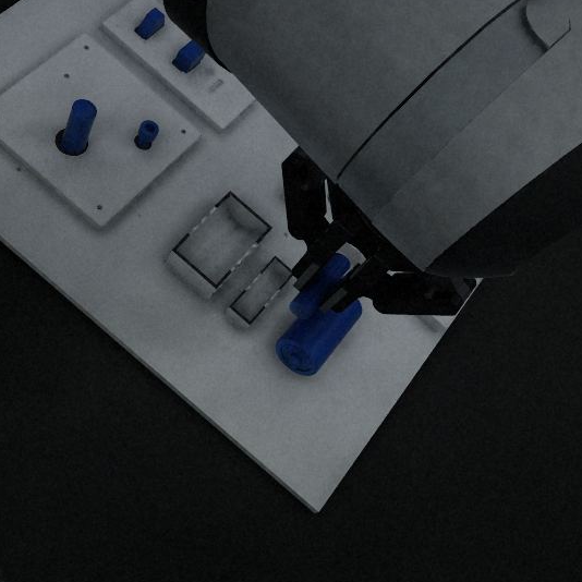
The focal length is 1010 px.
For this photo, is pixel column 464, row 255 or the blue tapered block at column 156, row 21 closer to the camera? pixel column 464, row 255
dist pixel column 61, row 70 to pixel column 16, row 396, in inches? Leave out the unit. 9.2
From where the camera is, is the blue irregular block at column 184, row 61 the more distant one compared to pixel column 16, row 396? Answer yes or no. Yes
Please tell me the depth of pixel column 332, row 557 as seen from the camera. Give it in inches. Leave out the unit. 25.2
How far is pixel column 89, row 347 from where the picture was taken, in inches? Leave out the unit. 25.0
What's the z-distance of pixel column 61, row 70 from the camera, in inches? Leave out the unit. 27.3
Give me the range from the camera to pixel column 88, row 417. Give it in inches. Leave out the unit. 24.3
